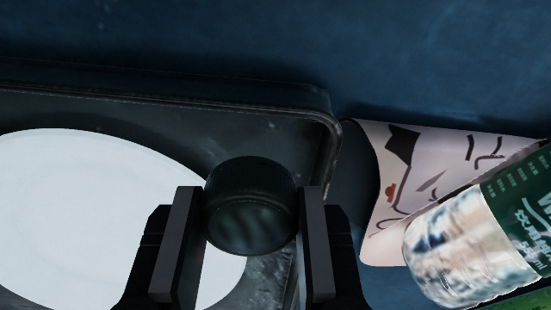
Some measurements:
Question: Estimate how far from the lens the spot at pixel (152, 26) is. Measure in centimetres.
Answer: 21.8 cm

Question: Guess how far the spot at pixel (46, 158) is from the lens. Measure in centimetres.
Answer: 26.3 cm

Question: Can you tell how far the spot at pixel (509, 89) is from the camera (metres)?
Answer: 0.239 m

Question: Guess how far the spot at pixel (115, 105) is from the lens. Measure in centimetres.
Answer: 24.5 cm

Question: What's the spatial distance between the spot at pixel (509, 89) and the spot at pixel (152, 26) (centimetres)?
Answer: 19.8 cm

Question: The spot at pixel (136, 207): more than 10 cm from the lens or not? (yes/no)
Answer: yes

